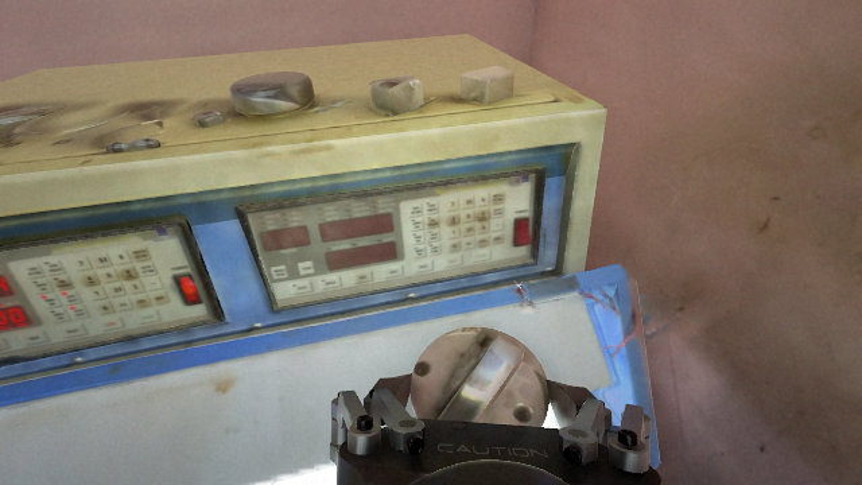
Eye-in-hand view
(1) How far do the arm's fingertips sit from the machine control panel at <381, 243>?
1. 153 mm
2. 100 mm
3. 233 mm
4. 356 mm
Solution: 1.
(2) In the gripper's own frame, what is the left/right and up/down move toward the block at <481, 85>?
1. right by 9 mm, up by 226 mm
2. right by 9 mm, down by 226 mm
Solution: 1.
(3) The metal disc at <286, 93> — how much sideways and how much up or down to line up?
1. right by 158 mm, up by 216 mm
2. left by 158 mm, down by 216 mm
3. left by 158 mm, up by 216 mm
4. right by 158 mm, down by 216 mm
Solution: 3.
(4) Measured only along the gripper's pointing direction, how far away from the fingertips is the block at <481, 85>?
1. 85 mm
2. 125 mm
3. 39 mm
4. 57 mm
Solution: 1.
